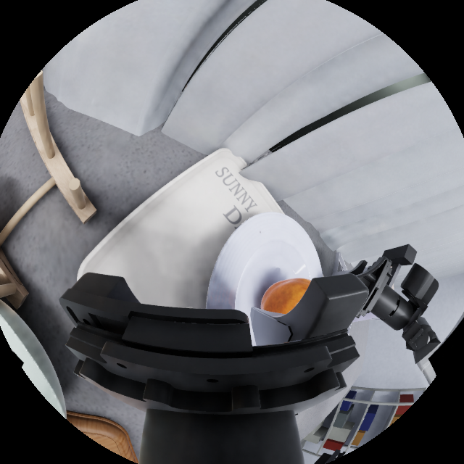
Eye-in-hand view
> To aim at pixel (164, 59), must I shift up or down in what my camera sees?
up
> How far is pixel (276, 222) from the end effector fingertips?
0.123 metres
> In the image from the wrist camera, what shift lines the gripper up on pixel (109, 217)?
left: 0.105 metres and up: 0.086 metres
